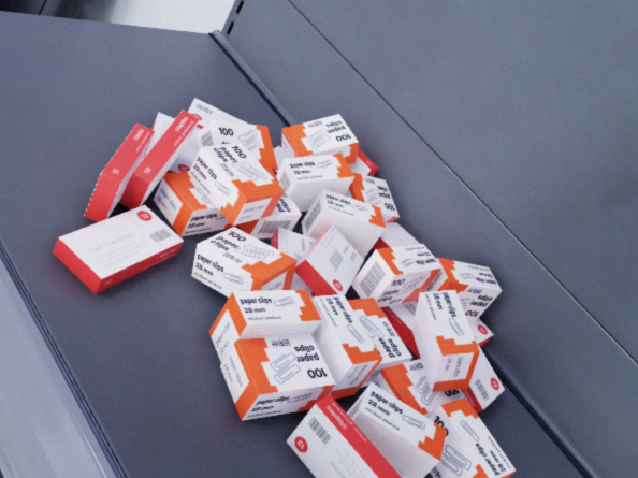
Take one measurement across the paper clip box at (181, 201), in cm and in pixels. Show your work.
Actual span ~ 4.7 cm
Opposite edges: (161, 181), (211, 231)
Span in the image = sqrt((211 - 161)**2 + (231 - 181)**2) = 71 px
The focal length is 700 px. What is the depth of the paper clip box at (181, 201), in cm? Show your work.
Distance from the camera = focal length * actual span / span in the image = 700 * 4.7 / 71 = 46.3 cm
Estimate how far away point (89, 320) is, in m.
0.380
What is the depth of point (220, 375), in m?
0.398
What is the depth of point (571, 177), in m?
0.495
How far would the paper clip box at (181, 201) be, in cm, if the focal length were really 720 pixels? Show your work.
Distance from the camera = focal length * actual span / span in the image = 720 * 4.7 / 71 = 47.7 cm
